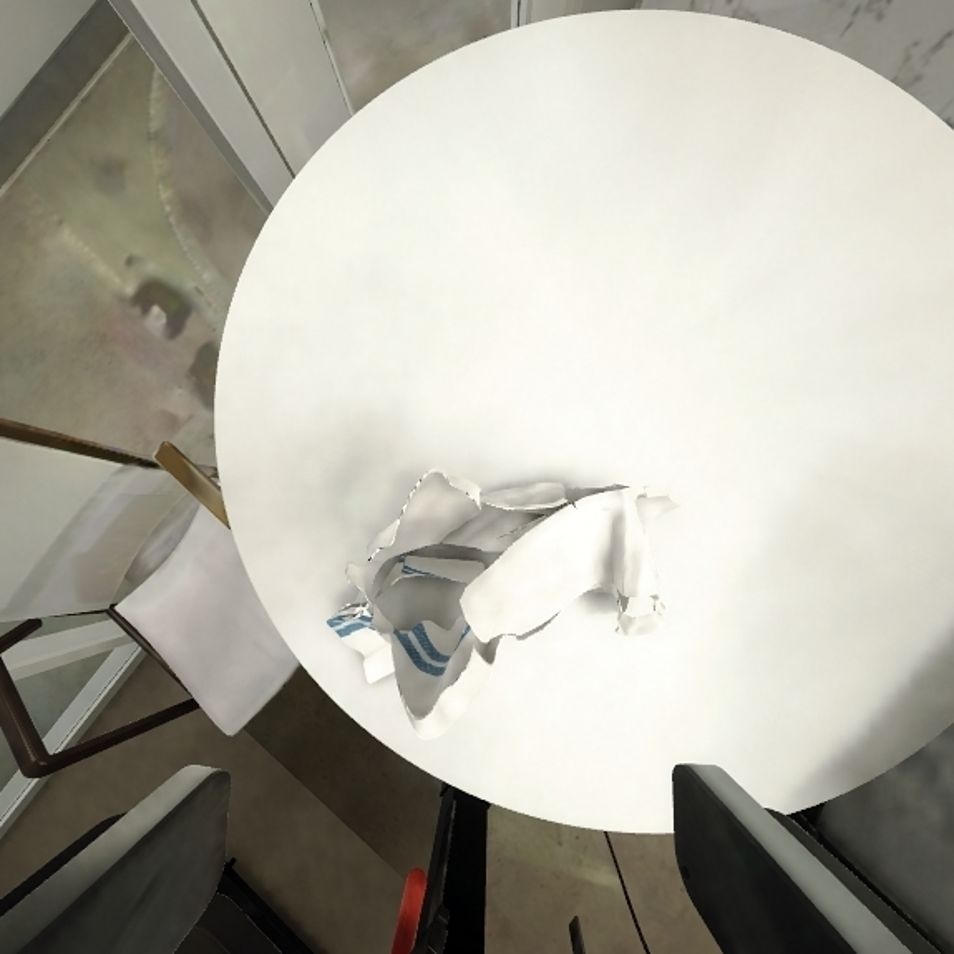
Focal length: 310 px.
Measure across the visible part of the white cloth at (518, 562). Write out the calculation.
True size ~ 30.6 cm
Opposite edges: (348, 645), (654, 496)
Size in pixels = sqrt((654 - 348)**2 + (645 - 496)**2) = 340 px
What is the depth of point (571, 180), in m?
0.344
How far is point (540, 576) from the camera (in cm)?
22.0
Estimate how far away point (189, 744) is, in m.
1.035
